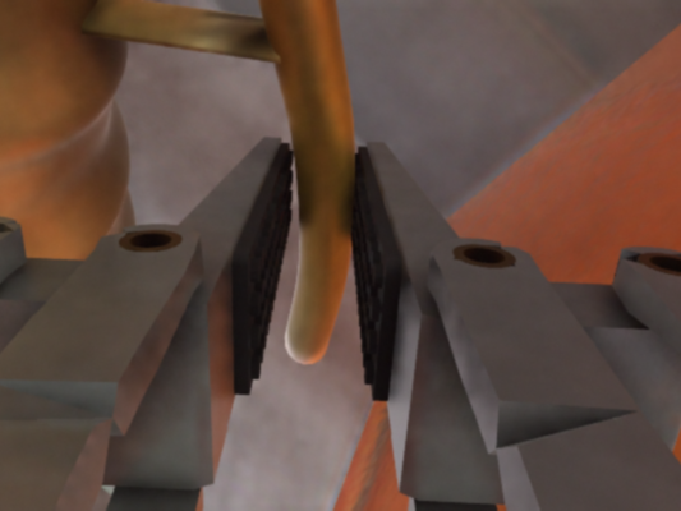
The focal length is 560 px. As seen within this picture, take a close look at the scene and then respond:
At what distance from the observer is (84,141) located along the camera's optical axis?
10.9cm

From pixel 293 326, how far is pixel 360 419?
0.117m

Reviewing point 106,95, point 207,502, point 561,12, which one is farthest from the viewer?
point 561,12

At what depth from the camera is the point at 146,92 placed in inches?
11.42

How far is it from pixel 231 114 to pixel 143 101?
2.36 inches

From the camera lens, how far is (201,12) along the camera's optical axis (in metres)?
0.101

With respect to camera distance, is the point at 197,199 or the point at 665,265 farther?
the point at 197,199

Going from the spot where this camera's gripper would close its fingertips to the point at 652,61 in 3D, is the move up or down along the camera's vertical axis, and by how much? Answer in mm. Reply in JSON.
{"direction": "up", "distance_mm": 90}

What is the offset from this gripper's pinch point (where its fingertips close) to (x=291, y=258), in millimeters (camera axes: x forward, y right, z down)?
(153, -21, 18)

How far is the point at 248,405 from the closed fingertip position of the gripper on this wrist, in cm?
11.5

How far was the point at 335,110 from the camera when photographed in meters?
0.102

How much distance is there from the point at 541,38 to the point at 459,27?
52 mm

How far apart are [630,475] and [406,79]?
392mm

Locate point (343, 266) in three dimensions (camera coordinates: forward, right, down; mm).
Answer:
(134, 1, 3)

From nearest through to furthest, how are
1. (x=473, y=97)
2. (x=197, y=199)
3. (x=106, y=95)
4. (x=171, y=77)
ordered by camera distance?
(x=106, y=95) < (x=197, y=199) < (x=171, y=77) < (x=473, y=97)

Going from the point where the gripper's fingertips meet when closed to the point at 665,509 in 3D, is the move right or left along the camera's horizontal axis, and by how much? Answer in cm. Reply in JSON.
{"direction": "right", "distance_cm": 1.9}

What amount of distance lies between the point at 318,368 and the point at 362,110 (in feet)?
0.751

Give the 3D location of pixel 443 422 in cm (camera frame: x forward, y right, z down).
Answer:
(5.6, 1.0, 1.7)

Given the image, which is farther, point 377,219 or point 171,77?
point 171,77

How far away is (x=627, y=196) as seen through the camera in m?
0.216

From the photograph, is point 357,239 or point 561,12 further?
point 561,12

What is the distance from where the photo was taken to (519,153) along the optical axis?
1.299 ft

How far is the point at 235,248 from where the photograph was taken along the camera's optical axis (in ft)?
0.223

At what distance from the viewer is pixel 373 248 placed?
0.249ft

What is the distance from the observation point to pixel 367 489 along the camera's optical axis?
0.204m

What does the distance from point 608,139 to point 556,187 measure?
0.105ft

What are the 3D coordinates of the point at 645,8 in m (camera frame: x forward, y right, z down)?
(0.335, 0.179, -0.145)
